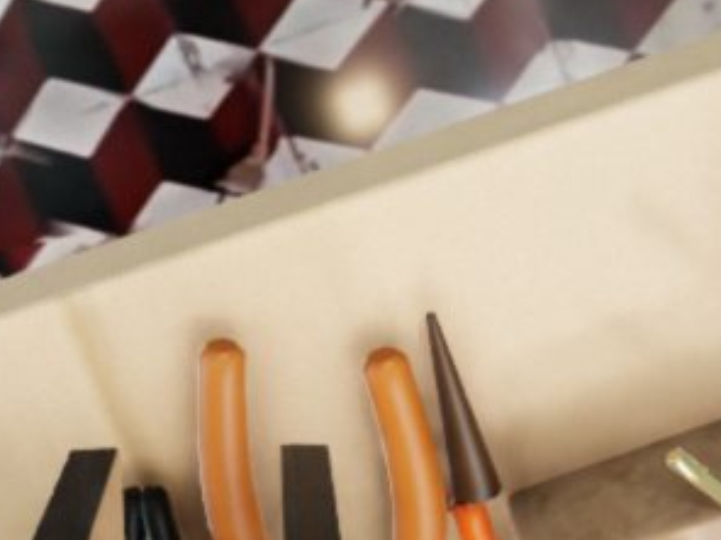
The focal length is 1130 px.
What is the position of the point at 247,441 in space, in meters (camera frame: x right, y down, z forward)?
(-0.022, 0.033, 0.219)

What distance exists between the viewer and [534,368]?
0.730 ft

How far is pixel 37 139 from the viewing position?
0.802 meters

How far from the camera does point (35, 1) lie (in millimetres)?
757

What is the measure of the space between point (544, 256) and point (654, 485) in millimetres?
48

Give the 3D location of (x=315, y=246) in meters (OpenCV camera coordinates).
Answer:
(-0.008, -0.004, 0.209)

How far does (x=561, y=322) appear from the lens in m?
0.218

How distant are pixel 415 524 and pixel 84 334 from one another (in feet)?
0.242

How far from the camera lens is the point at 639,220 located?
210mm

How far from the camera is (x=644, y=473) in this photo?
0.223 m

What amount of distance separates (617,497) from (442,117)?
611 millimetres

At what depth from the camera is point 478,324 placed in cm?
21.8

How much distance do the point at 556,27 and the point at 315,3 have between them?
170mm

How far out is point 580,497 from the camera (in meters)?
0.224

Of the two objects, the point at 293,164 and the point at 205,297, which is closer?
the point at 205,297
